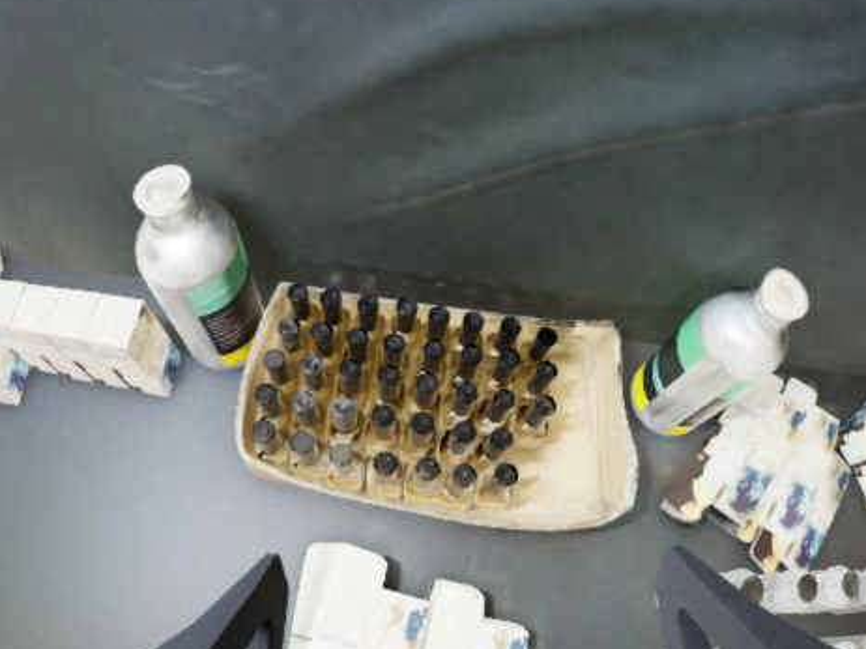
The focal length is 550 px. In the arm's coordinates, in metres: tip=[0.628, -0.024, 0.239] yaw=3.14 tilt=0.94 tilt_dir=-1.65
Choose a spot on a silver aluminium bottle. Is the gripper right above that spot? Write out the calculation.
Silver aluminium bottle: at (722, 326)
Where the gripper would land: (411, 591)
Error right in the picture ≈ 0.188 m
Error up in the picture ≈ 0.149 m
Picture right, in the arm's axes = (cos(yaw), sin(yaw)) = (cos(3.14), sin(3.14)) = (-1.000, 0.002)
Picture up, in the arm's axes = (-sin(yaw), cos(yaw)) = (-0.002, -1.000)
Move = error right × picture right + error up × picture up = 0.188 × (-1.000, 0.002) + 0.149 × (-0.002, -1.000) = (-0.188, -0.149) m
New position = tip + move = (0.628, -0.024) + (-0.188, -0.149) = (0.440, -0.173) m
Length of the move = √((-0.188)² + (-0.149)²) = 0.240 m
Lined up (within 0.02 m)? 0.240 ≥ 0.02, so no
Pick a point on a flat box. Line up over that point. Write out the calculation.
Flat box: at (764, 418)
Where the gripper would land: (411, 591)
Error right in the picture ≈ 0.301 m
Error up in the picture ≈ 0.125 m
Picture right, in the arm's axes = (cos(yaw), sin(yaw)) = (cos(3.14), sin(3.14)) = (-1.000, 0.002)
Picture up, in the arm's axes = (-sin(yaw), cos(yaw)) = (-0.002, -1.000)
Move = error right × picture right + error up × picture up = 0.301 × (-1.000, 0.002) + 0.125 × (-0.002, -1.000) = (-0.301, -0.124) m
New position = tip + move = (0.628, -0.024) + (-0.301, -0.124) = (0.327, -0.148) m
Length of the move = √((-0.301)² + (-0.124)²) = 0.326 m
Lined up before moving (within 0.02 m)? 0.326 ≥ 0.02, so no
